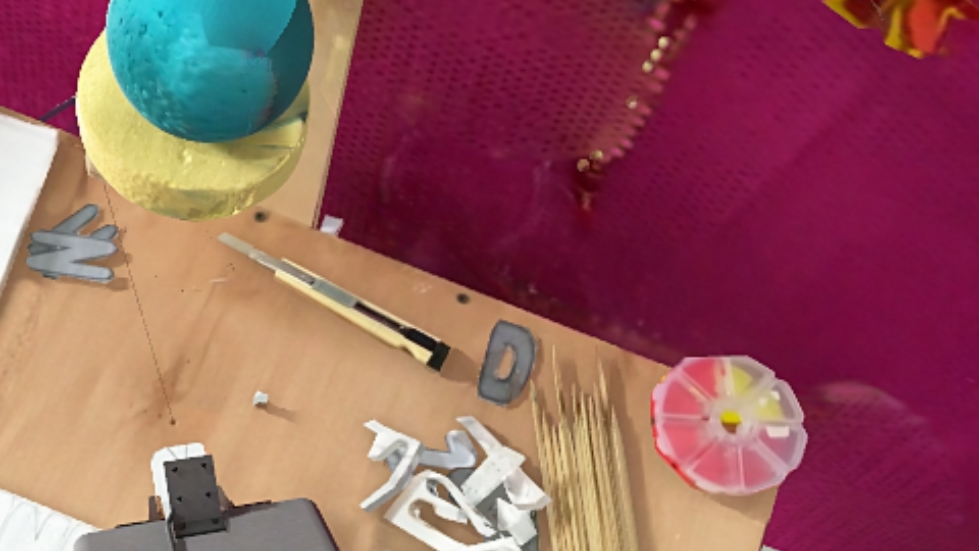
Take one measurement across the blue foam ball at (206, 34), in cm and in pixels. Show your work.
Real size ≈ 8.0 cm
Edge pixels: (106, 34), (313, 34)
Size in pixels = 313 - 106 = 207 px
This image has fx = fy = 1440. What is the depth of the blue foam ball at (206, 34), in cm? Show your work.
Distance = focal length * real size / size in pixels = 1440 * 8.0 / 207 = 55.7 cm
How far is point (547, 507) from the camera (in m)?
0.945
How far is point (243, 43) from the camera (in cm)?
54.2
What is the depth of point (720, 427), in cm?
96.4
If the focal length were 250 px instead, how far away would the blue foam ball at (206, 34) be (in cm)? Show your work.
Distance = focal length * real size / size in pixels = 250 * 8.0 / 207 = 9.7 cm
